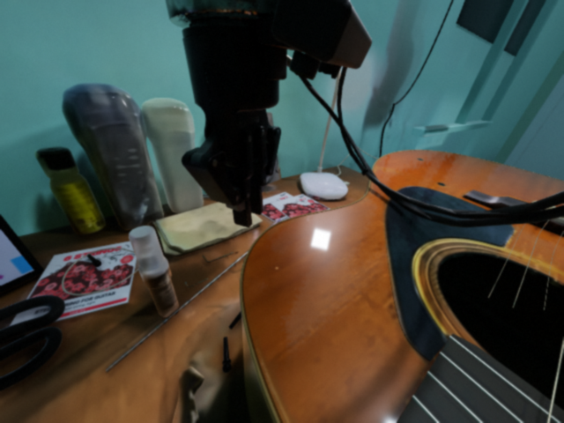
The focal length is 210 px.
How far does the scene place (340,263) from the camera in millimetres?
139

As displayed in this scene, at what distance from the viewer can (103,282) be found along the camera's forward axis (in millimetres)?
239

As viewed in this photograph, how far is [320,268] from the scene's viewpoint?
0.437 ft

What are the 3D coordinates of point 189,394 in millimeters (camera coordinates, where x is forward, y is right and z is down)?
(152, -66, 132)

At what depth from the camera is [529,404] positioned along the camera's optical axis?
0.267ft

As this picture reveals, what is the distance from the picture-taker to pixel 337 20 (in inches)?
3.72

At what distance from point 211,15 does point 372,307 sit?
200 millimetres

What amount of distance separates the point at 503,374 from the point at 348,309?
6.5 centimetres

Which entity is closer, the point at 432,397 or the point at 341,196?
the point at 432,397

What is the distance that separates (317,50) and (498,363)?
0.544 feet

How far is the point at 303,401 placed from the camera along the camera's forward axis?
0.259 feet

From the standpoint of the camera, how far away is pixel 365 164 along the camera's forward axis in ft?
0.790

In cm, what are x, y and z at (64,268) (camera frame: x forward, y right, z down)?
(25.1, -25.9, 6.8)

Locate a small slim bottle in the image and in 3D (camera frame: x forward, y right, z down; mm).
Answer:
(159, 278), at (182, -106, 58)

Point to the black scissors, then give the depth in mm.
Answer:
[49,349], 173 mm

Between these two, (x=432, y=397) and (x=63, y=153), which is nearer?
(x=432, y=397)

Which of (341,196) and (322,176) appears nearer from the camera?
(341,196)

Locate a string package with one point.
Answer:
(70, 272)

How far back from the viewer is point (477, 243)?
0.170 metres

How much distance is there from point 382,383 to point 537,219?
104mm

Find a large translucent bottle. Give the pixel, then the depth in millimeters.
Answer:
(133,188), 291 millimeters
